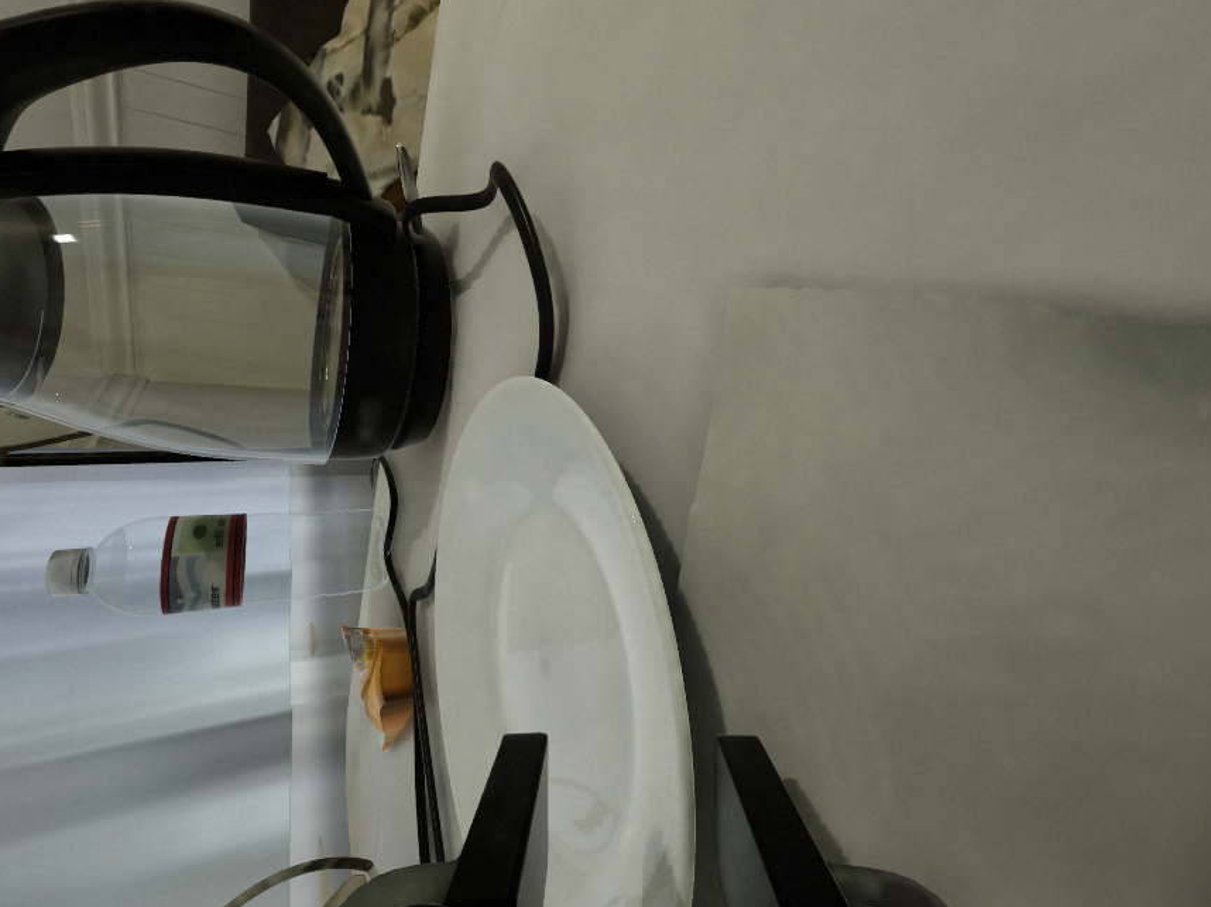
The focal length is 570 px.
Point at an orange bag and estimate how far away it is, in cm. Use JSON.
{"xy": [390, 655], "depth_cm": 33.3}
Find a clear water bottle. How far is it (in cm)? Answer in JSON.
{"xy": [139, 553], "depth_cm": 34.7}
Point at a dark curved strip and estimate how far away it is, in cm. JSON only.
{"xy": [354, 865], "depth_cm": 28.0}
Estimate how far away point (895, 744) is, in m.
0.082
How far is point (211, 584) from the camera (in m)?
0.362
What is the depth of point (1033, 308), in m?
0.066
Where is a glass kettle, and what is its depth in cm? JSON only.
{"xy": [158, 306], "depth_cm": 22.7}
